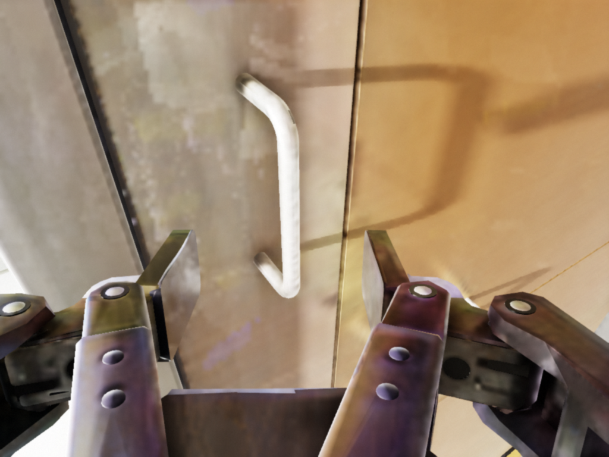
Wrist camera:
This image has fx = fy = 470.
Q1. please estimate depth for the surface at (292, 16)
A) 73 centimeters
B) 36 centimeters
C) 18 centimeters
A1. C

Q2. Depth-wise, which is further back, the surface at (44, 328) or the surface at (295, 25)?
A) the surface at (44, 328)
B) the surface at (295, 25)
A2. B

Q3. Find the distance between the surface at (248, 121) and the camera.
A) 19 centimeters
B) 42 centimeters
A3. A

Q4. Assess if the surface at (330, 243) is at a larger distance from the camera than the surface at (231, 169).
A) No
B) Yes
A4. B

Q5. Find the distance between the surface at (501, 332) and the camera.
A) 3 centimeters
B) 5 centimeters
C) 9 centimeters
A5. C

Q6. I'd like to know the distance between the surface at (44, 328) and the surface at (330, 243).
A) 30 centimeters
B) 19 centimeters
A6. B

